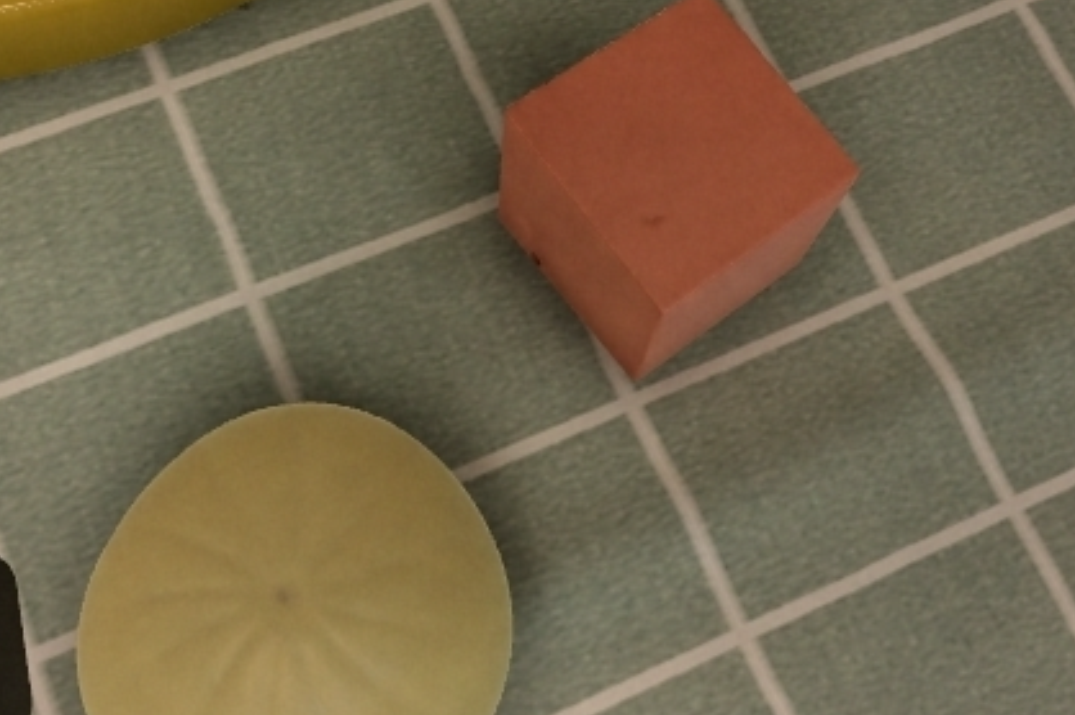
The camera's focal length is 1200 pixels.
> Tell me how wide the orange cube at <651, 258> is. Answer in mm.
46mm.
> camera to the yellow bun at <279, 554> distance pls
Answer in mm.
137mm.
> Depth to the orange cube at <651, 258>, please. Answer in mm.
155mm.
